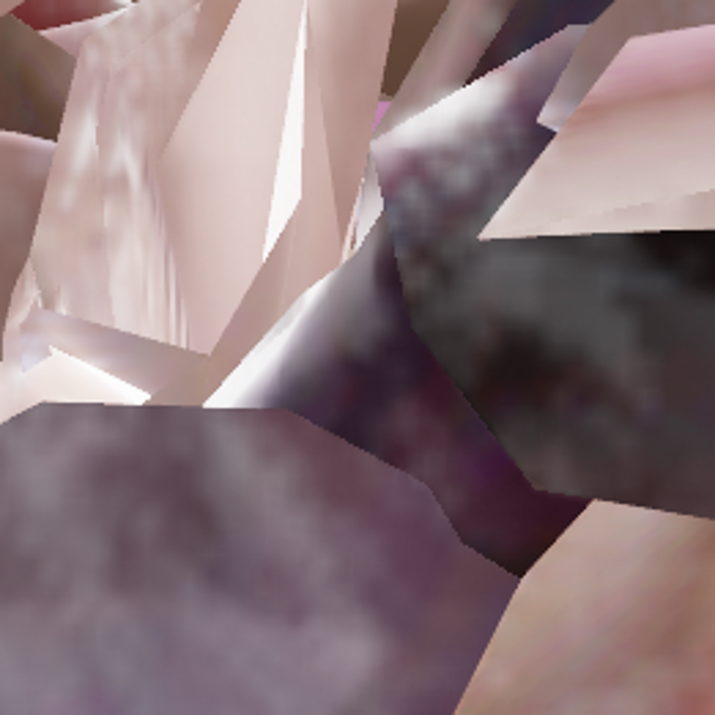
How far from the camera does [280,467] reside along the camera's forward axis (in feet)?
0.215

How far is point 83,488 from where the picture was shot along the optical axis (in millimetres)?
64

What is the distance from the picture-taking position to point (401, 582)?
6.4cm

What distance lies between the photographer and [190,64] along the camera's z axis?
0.316 feet

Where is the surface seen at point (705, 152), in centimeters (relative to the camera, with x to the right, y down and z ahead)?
(0.4, -0.2, 1.9)

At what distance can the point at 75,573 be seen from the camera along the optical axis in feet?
0.206

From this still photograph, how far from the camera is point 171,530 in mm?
63

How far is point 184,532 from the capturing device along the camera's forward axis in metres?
0.063

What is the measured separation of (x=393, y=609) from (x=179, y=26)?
0.043 metres

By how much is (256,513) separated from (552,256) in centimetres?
1.4

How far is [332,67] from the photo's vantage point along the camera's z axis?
3.43 inches

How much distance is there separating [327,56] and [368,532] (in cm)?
3.1

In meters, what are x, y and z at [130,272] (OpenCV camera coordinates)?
(-0.011, -0.004, 0.090)

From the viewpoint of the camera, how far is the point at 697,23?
4.0cm

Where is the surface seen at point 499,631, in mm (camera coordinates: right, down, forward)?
(5, 9, 57)
